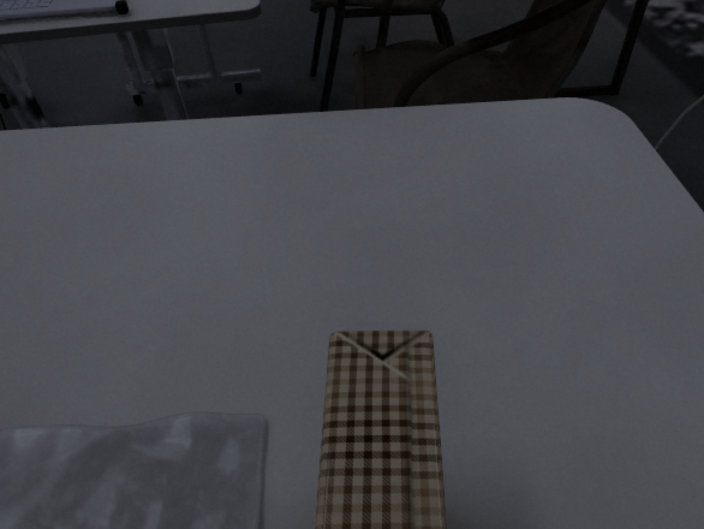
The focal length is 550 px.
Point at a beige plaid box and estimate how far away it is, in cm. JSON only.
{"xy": [380, 485], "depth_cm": 12.9}
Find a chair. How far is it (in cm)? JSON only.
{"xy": [554, 54], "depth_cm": 119.8}
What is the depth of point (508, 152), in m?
0.416
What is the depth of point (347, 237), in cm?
35.0
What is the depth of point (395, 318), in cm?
30.5
